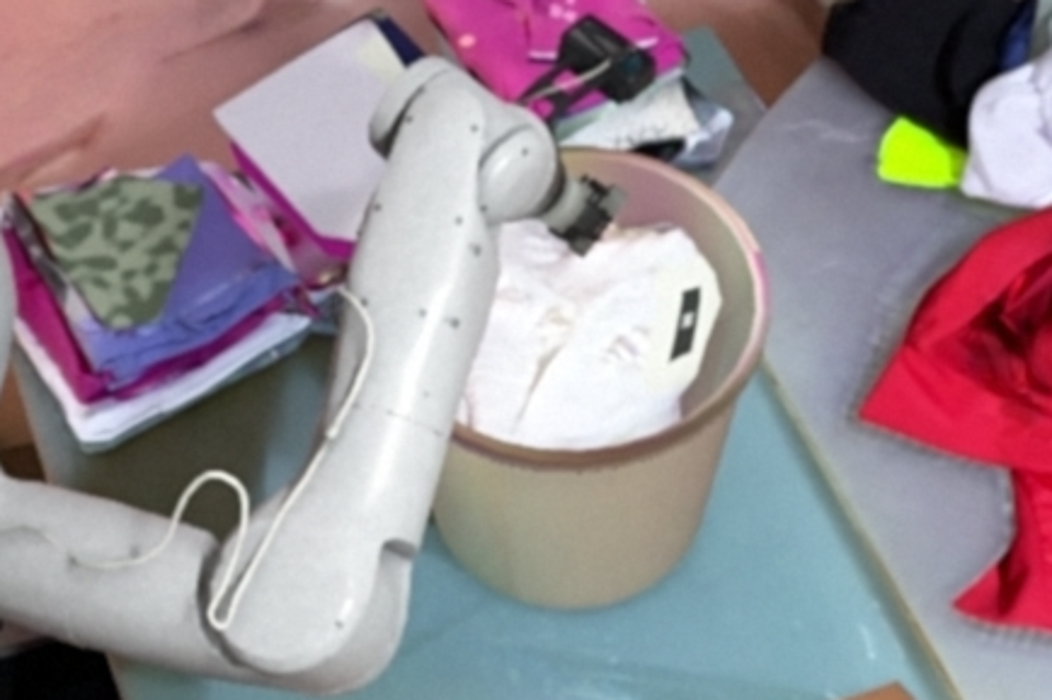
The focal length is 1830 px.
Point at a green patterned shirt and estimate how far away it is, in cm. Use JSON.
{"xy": [81, 233], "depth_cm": 174.2}
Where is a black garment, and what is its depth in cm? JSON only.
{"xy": [895, 30], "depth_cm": 177.4}
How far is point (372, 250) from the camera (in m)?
1.13
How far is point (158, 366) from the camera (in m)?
1.71
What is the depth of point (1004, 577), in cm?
144.9
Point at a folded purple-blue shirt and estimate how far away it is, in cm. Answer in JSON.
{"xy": [216, 253], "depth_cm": 173.2}
